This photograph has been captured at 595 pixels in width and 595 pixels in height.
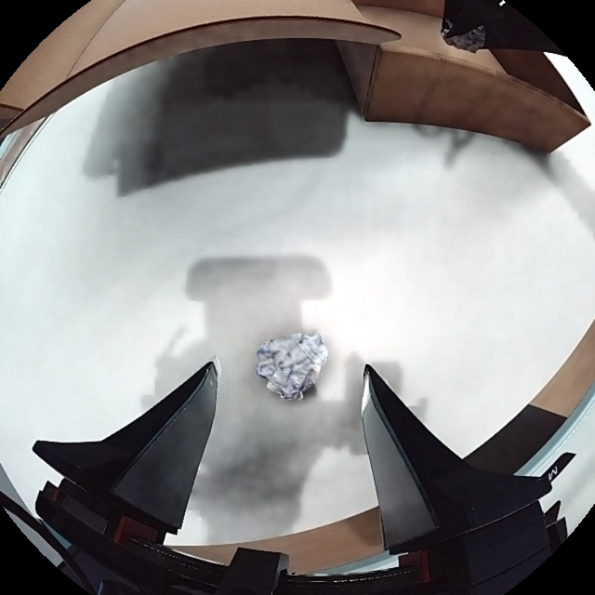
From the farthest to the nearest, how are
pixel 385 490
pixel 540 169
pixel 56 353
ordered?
pixel 56 353 → pixel 540 169 → pixel 385 490

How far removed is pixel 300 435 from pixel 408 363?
0.241ft

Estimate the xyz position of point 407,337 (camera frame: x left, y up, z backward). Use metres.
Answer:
(-0.060, -0.021, -0.125)

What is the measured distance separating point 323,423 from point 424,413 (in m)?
0.06

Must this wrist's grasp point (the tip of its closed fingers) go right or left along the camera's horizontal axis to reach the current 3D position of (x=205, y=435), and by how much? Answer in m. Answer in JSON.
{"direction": "left", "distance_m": 0.035}

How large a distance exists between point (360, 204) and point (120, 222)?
15.9 centimetres

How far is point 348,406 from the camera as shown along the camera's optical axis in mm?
127

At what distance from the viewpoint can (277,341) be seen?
0.356 feet

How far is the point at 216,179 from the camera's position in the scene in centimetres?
13.4

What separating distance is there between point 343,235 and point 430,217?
5.4cm

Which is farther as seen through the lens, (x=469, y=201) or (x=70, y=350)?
(x=70, y=350)

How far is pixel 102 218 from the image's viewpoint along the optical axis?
0.462 ft

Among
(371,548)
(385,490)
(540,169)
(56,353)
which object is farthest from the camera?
(371,548)

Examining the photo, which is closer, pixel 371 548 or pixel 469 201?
pixel 469 201

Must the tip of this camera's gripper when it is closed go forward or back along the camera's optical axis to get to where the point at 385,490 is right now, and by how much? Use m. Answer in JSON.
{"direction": "back", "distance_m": 0.042}

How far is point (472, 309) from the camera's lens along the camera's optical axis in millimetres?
122

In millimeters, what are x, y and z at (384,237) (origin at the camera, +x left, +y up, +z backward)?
(-47, 32, -126)

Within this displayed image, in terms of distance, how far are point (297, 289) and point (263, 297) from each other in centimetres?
1.8

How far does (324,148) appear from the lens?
0.13m

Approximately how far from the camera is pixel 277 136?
0.13 m

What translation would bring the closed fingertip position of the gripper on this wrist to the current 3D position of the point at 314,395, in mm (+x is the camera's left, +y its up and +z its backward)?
(-13, -19, -22)

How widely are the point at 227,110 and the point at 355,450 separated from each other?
236 mm

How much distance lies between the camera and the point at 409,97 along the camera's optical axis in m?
0.10

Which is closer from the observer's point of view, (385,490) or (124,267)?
(385,490)

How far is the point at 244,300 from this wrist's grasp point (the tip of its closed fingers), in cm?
4.8

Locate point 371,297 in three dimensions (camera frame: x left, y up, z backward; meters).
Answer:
(-0.039, 0.000, -0.127)

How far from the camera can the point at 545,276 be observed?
0.12m
